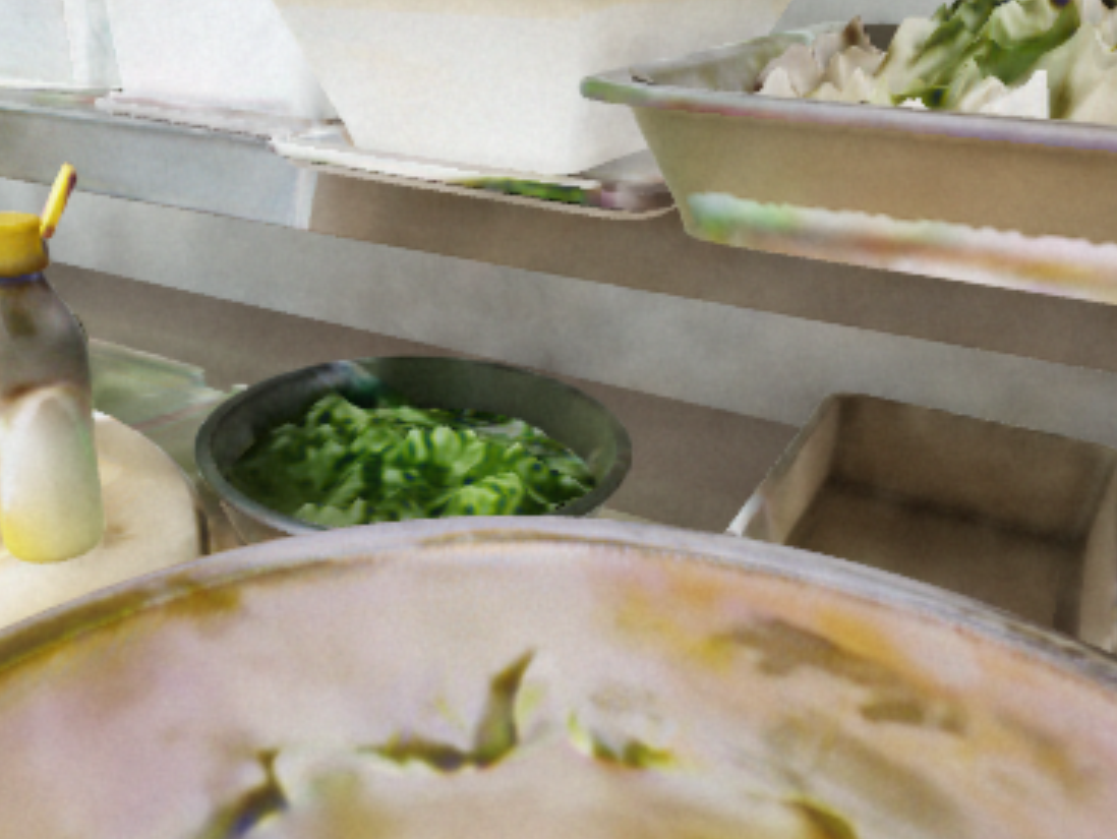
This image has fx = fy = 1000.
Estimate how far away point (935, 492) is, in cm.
61.5
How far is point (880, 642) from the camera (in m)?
0.295
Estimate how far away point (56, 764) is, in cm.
27.3
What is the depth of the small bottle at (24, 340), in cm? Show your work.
Actual size ~ 15.7 cm
Edge pixels: (13, 210), (44, 563)
Apparent size = sqrt((44 - 13)**2 + (563 - 210)**2) = 354 px
Depth = focal length * actual size / apparent size = 1000 * 15.7 / 354 = 44.4 cm
